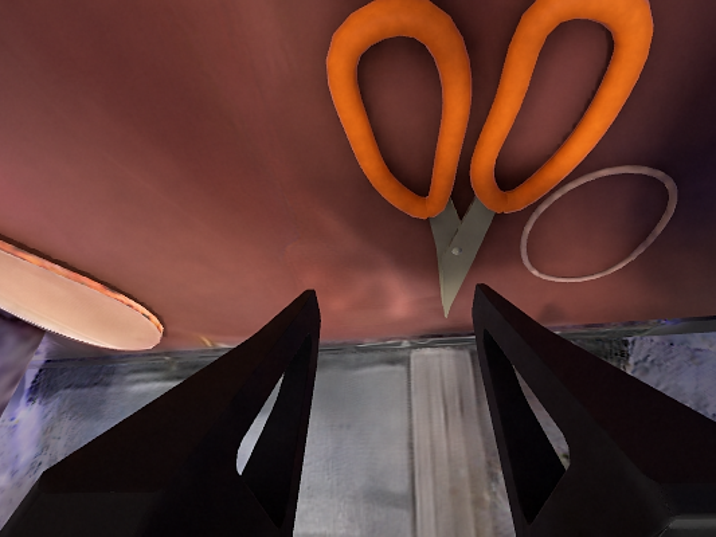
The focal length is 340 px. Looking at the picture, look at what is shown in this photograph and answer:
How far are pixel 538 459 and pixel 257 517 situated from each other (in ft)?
0.22

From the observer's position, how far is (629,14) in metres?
0.08

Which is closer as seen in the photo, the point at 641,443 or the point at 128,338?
the point at 641,443

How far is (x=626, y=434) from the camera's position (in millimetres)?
45

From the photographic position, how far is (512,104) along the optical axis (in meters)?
0.10

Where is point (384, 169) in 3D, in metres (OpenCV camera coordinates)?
(0.011, -0.038, 0.131)

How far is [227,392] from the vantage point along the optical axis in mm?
63

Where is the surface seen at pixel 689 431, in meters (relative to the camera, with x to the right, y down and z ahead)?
(0.046, 0.023, 0.044)

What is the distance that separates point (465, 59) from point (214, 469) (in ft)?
0.37

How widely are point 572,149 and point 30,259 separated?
262 mm

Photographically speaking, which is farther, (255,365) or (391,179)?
(391,179)

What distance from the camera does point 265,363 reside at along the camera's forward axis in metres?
0.07

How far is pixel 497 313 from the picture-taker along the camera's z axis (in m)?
0.09

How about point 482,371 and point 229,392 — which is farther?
point 482,371

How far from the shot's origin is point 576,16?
0.09 m

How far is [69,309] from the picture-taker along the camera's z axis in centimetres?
22.8

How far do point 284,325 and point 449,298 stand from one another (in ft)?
0.47

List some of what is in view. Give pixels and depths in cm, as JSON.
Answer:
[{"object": "wooden rice paddle", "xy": [26, 290], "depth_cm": 21.1}, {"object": "ring", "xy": [657, 172], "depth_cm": 12.9}, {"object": "orange handled scissors", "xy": [443, 215], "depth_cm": 15.5}]
